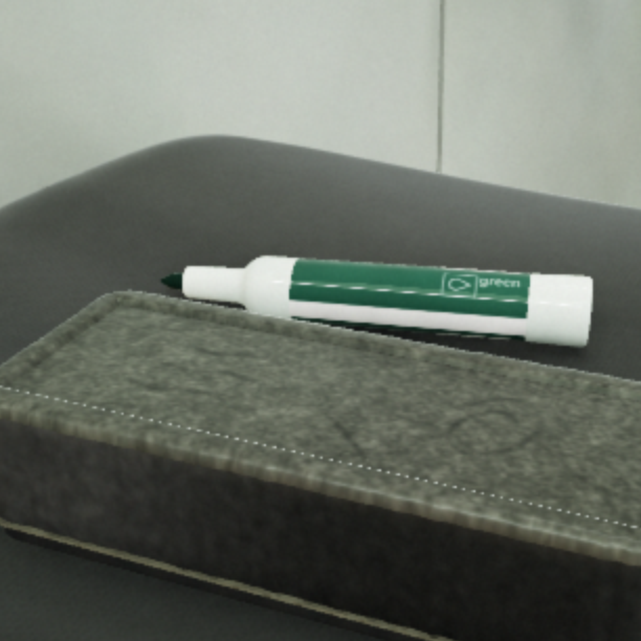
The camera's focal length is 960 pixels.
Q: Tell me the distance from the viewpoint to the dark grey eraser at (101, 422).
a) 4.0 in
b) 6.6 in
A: b)
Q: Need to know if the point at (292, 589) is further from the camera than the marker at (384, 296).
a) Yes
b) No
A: b)
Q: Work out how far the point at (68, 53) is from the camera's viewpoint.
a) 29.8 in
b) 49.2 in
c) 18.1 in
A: c)
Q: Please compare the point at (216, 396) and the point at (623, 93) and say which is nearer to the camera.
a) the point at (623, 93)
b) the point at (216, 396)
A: b)
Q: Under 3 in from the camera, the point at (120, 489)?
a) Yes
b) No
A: b)
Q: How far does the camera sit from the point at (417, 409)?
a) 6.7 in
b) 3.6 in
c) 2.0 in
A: a)
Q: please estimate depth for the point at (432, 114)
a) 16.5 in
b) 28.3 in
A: b)
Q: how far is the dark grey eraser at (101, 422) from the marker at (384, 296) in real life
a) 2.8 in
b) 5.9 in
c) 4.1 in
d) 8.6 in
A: c)
